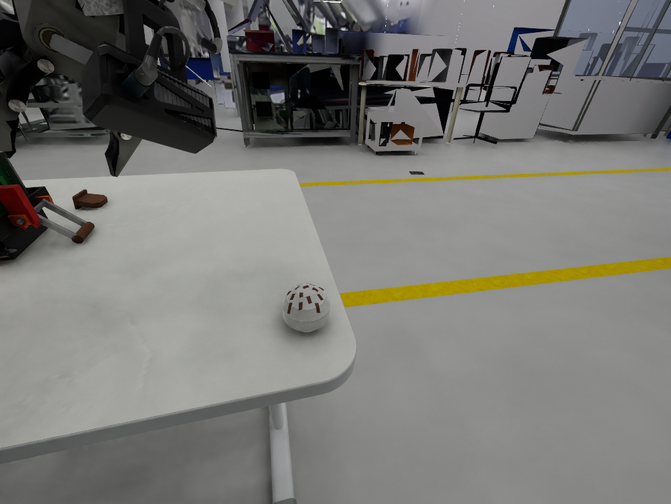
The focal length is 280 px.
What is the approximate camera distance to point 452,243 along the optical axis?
1.708 m

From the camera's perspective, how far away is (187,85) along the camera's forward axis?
182mm

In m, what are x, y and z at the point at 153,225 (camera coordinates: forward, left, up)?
(0.453, 0.294, 0.043)

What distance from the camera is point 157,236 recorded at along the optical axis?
16.72 inches

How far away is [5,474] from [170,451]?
1.288ft

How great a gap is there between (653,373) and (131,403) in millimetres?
1544

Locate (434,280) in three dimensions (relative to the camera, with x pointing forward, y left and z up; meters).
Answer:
(1.406, -0.495, -0.143)

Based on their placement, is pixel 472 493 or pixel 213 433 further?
pixel 213 433

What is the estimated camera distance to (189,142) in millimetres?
192

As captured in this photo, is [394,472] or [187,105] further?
[394,472]

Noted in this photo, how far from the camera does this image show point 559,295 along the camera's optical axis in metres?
1.334

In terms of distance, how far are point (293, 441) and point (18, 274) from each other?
0.725 meters

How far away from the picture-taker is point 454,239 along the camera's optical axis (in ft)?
5.757

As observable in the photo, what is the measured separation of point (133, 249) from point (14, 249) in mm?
130

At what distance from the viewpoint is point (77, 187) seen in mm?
579

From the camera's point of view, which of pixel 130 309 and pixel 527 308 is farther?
pixel 527 308

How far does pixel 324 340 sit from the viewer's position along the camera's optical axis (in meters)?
0.271
